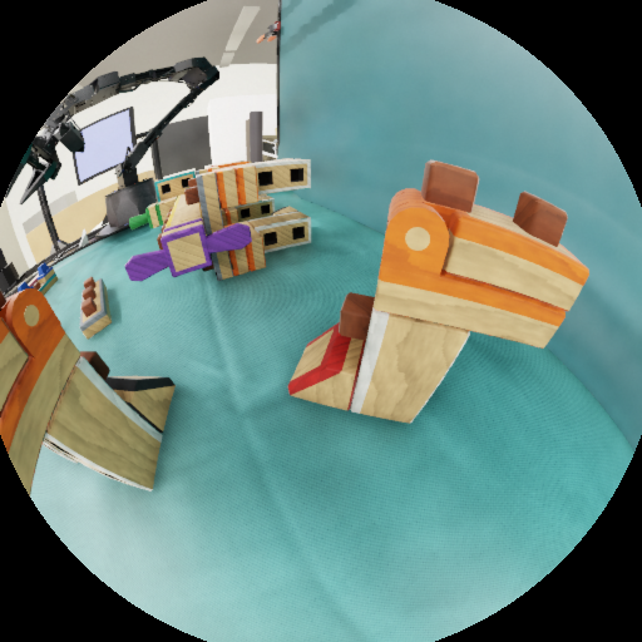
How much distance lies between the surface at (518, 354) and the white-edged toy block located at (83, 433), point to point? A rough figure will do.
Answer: 10 inches.
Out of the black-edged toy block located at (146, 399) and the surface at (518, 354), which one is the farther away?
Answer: The surface at (518, 354).
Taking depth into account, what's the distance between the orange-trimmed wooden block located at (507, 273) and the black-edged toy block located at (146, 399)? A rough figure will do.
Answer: 6 inches.
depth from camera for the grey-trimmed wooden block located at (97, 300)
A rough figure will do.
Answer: 6 inches.
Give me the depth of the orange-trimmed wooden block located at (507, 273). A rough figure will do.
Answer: 2 inches.
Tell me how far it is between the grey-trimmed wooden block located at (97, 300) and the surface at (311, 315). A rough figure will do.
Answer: 8 inches.
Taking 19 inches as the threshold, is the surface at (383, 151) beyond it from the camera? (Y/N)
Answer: N.
